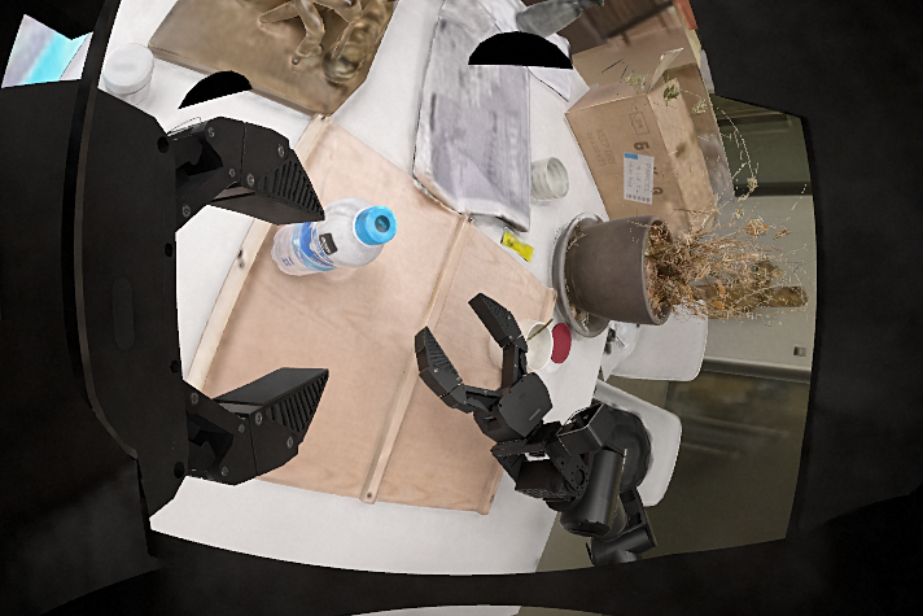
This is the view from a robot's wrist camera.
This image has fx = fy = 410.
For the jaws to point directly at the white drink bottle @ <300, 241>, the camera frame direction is up.
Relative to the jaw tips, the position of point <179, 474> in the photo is lower.
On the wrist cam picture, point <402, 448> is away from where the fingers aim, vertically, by 9.3 inches down.
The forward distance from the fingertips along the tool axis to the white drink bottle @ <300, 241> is 6.2 inches.
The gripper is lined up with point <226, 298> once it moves 7.2 inches to the left and 0.2 inches down.
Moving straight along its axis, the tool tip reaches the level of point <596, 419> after 7.1 inches.
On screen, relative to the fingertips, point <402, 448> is lower.
